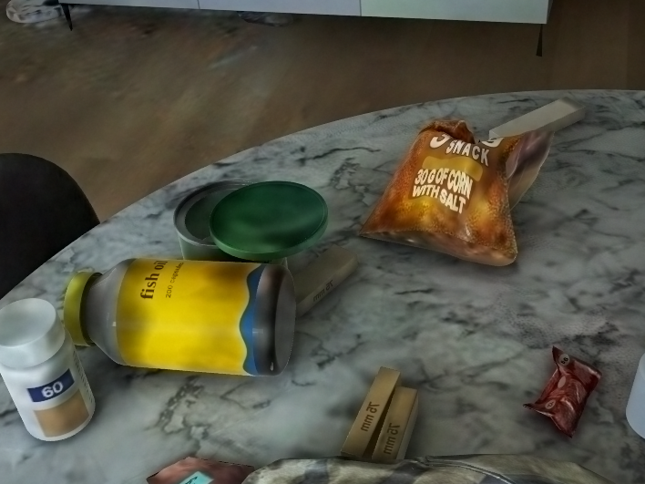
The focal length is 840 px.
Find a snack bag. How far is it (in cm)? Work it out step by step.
Position in the image: (465, 220)
Edges: (440, 252), (468, 130)
Size in pixels = √((468 − 440)² + (252 − 130)²) = 125 px
Physical size ≈ 10.3 cm
Depth = focal length × physical size / size in pixels = 840 × 10.3 / 125 = 69.2 cm
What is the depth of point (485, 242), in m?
0.65
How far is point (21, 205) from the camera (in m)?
0.83
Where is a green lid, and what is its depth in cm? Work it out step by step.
Position in the image: (275, 211)
Edges: (210, 232), (327, 208)
Size in pixels = √((327 − 210)² + (232 − 208)²) = 119 px
Physical size ≈ 9.1 cm
Depth = focal length × physical size / size in pixels = 840 × 9.1 / 119 = 64.2 cm
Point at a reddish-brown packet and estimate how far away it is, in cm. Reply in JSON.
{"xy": [186, 477], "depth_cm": 53.9}
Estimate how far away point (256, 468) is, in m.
0.55
